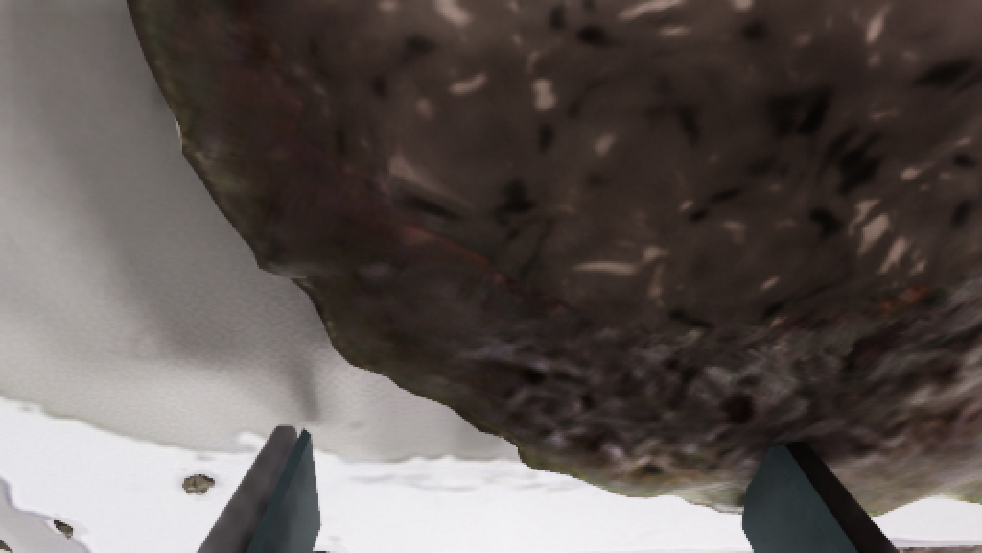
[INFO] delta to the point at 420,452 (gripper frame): left by 2.4 cm, then down by 1.3 cm, then forward by 2.6 cm
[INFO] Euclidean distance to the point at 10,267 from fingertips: 9.8 cm
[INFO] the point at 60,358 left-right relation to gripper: left
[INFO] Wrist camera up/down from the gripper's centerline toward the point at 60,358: up
